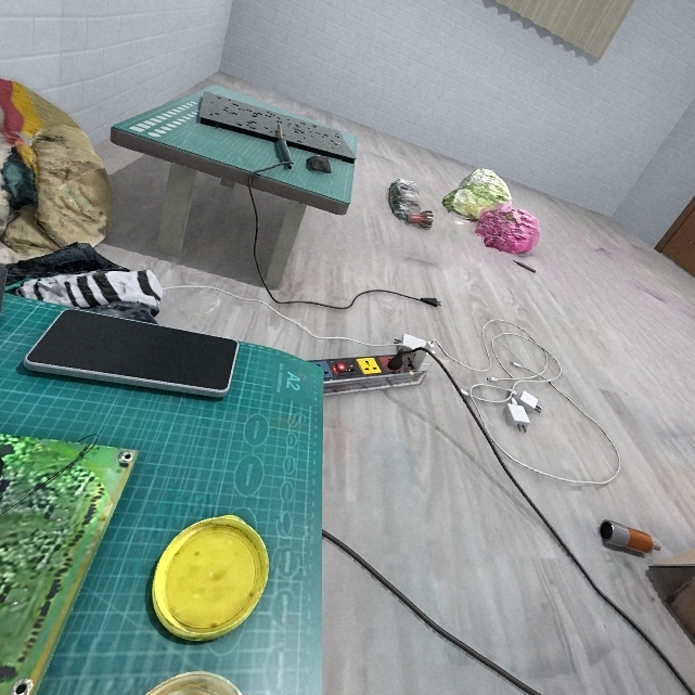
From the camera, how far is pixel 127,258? 37.9 in from the camera.
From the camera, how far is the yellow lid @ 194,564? Somewhere near 13.6 in.
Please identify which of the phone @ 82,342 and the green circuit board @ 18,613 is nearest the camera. The green circuit board is closer to the camera.
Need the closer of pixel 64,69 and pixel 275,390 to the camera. Pixel 275,390, it seems.
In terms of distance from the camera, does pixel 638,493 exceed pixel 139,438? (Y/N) Y
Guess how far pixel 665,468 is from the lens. That's 38.1 in.
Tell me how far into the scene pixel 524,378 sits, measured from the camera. It's 41.2 in away.
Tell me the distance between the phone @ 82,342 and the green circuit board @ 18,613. Around 8.6 in, point to point.
